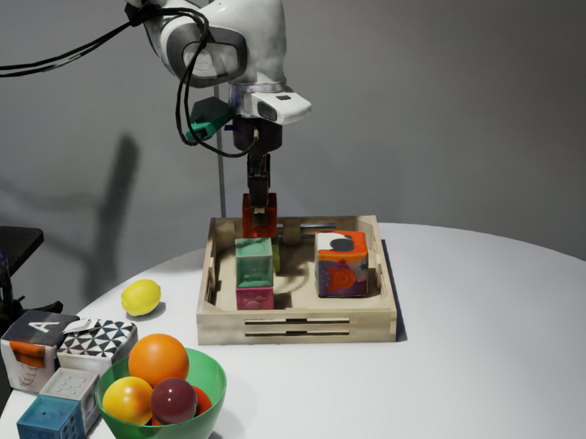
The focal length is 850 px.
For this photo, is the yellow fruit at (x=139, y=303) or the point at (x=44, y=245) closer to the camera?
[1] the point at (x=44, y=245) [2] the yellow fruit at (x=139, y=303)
2

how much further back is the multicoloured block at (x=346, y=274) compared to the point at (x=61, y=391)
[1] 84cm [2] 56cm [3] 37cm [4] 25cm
4

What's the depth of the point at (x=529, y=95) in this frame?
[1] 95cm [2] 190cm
2

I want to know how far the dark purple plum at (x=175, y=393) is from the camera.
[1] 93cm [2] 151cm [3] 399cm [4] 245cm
1

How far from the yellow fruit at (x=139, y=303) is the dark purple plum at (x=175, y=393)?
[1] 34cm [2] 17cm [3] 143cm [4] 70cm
1

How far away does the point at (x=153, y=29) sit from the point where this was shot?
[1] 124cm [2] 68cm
1

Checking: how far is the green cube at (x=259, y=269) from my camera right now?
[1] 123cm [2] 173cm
1

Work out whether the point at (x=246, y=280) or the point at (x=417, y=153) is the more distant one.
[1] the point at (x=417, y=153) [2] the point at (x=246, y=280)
1

